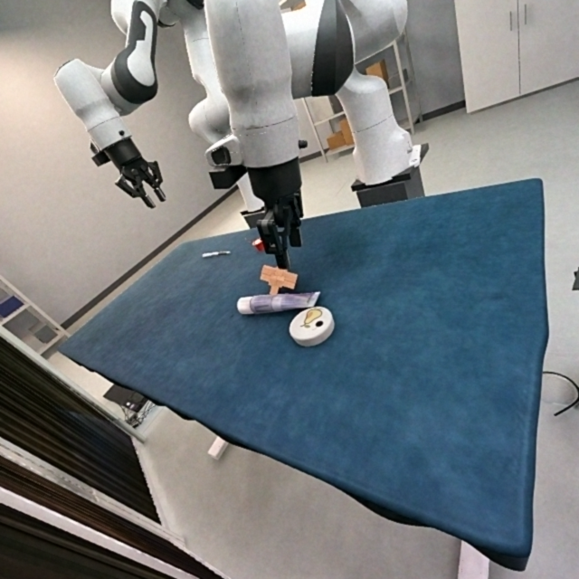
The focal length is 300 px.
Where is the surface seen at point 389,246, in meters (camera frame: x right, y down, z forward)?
(0.193, -0.083, 0.582)

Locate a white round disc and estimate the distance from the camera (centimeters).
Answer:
(310, 323), 47.4 centimeters

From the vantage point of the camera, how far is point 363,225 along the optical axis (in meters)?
0.695

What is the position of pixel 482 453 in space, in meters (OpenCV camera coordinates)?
(0.170, 0.144, 0.265)

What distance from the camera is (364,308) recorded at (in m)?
0.477

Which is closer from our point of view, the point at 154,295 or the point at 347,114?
the point at 347,114

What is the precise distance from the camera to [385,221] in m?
0.666

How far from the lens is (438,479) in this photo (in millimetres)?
264

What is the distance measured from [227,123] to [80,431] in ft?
3.880

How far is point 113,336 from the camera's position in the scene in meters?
0.820

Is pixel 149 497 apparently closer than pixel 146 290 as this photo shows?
No

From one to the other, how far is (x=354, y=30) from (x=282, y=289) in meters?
0.577

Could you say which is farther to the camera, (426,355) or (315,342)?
(315,342)

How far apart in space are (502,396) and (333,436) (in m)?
0.175

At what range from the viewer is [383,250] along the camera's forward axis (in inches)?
22.89

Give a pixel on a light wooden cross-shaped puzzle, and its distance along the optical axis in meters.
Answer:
(271, 277), 0.577 meters

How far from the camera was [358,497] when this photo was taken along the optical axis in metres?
0.286

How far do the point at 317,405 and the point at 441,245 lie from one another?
0.344m

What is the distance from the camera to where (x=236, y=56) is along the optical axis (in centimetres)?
31.6
